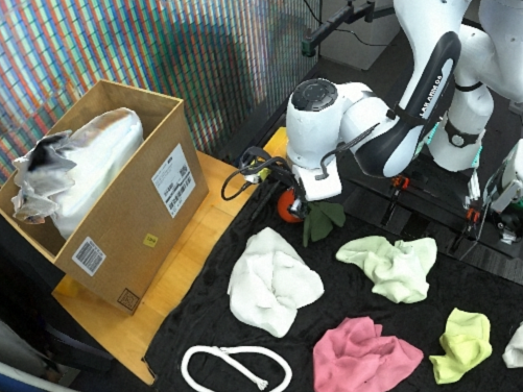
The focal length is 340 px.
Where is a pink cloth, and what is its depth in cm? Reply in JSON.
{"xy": [372, 358], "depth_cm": 54.5}
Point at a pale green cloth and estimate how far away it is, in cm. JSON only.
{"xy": [375, 258], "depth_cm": 70.7}
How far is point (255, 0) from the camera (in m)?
1.46
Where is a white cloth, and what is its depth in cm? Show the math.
Location: (268, 270)
Edges: (239, 258), (297, 312)
Span in pixels = sqrt((297 - 239)**2 + (312 - 258)**2) = 79 px
Actual span ~ 16.9 cm
Distance from the camera = focal length * actual span / span in pixels = 340 * 16.9 / 79 = 72.7 cm
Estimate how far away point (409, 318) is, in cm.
66.3
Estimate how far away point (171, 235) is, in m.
0.75
